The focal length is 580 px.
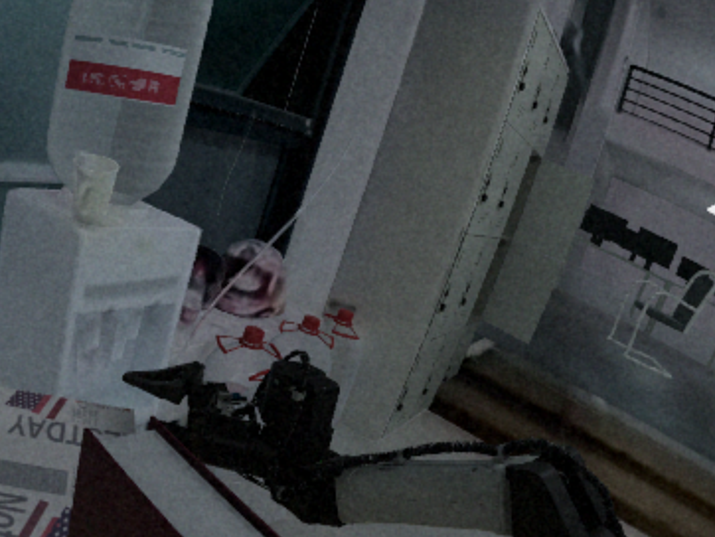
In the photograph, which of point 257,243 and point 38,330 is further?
point 257,243

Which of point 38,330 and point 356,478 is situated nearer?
point 356,478

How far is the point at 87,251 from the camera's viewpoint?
90.4 centimetres

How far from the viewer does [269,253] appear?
2.080 metres

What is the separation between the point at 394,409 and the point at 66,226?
167.8 centimetres

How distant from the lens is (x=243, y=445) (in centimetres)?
55.4

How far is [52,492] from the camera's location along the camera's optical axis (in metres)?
0.414

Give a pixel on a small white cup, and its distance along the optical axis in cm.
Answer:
(85, 178), 85.0 cm

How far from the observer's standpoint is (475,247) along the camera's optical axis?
233.8 cm

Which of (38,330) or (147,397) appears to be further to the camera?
(147,397)

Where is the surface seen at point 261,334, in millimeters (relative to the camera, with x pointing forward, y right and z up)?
(1685, -283, -196)

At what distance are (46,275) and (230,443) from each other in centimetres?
59.7

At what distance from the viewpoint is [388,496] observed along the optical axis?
0.466 metres

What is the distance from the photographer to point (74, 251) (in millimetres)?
894

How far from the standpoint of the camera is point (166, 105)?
3.102ft

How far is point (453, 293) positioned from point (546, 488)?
1979 mm

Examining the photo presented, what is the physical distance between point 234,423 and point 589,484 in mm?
352

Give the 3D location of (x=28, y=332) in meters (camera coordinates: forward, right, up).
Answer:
(0.965, -0.621, -0.112)
